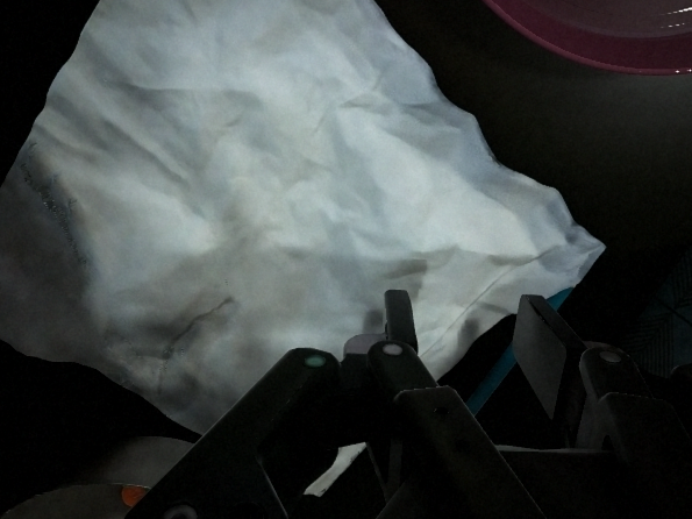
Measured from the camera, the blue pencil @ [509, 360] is 23 centimeters away.
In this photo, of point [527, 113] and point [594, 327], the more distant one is point [594, 327].
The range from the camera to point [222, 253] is 21 centimeters.
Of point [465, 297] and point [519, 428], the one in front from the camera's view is point [465, 297].
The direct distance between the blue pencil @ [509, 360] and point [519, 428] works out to 5 centimeters.
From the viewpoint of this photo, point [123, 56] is 18 centimeters away.
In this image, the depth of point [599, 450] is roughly 9 centimeters.
